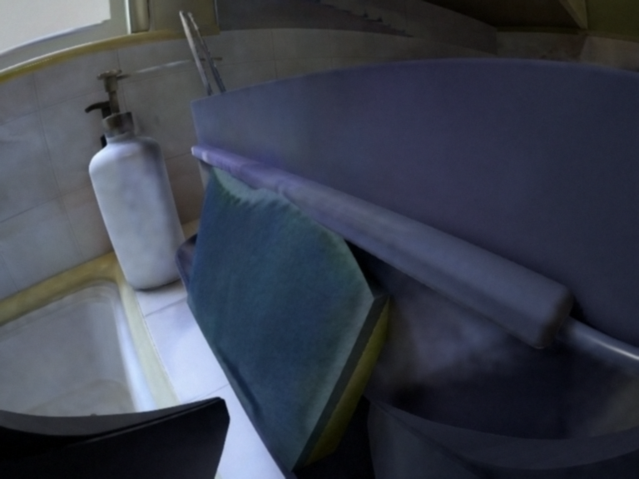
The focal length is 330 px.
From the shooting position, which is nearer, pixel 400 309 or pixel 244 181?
pixel 400 309

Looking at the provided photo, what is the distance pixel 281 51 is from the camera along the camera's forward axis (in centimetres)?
43.0

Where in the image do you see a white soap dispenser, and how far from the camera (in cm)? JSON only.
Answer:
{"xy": [138, 192], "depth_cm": 24.5}

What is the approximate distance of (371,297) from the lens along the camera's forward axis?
0.230 feet

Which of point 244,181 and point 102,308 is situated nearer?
point 244,181

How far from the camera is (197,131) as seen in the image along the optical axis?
21.3cm

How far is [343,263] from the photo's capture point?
76 mm

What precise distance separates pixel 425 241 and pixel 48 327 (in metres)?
0.450

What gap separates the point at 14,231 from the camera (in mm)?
276

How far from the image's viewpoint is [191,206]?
0.426 m

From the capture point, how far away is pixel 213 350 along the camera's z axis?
13.8 centimetres

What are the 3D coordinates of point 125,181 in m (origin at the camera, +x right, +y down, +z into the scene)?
(-0.161, -0.048, 0.236)

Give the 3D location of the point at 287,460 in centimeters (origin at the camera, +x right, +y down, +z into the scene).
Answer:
(-1.0, 7.0, 8.7)

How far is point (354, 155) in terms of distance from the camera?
73mm

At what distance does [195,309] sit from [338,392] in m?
0.107

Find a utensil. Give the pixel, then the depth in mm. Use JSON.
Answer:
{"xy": [185, 25], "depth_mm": 230}

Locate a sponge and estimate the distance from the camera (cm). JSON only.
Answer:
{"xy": [323, 344], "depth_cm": 7.9}

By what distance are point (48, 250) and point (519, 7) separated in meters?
1.002

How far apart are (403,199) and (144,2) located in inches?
17.55

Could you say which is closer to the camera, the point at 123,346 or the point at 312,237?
the point at 312,237
